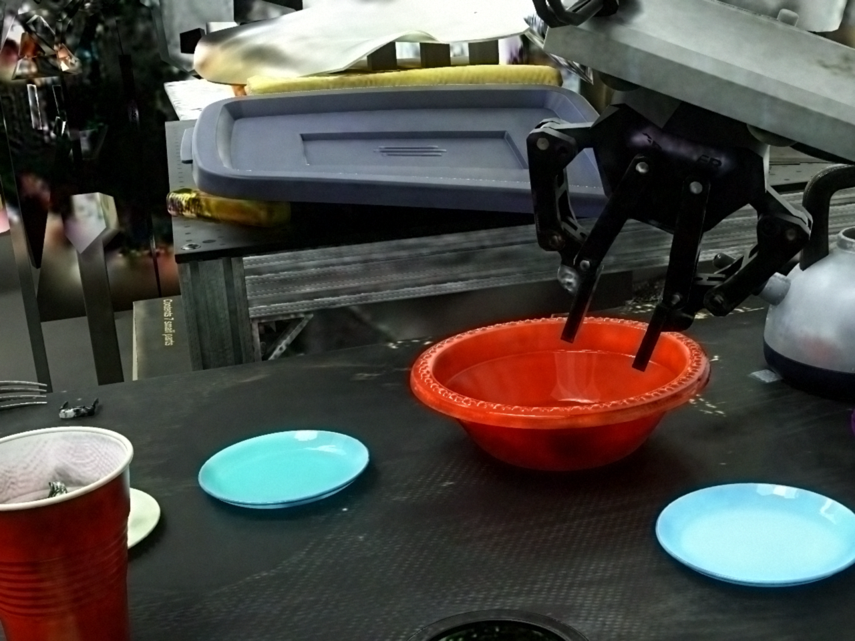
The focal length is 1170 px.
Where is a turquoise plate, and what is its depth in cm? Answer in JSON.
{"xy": [266, 468], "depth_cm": 69.7}
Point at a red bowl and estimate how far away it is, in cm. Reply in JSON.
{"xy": [600, 410], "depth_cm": 61.9}
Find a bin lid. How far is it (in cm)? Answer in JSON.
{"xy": [240, 147], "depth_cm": 99.2}
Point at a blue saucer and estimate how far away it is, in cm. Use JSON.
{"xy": [804, 532], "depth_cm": 58.1}
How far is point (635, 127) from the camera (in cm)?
52.9
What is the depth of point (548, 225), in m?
0.559
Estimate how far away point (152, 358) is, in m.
1.140
